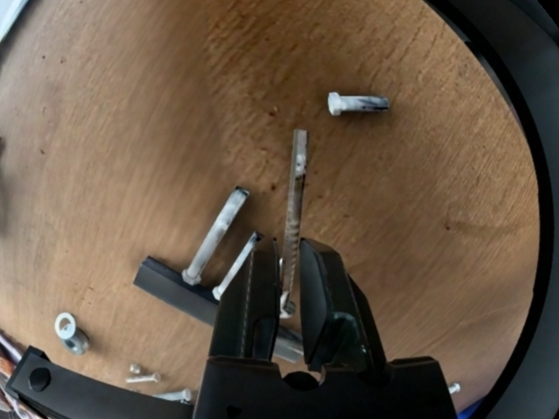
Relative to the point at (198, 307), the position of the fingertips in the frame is higher.
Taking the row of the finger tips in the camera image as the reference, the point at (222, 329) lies below it.
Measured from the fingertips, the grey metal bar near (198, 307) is 7.3cm away.
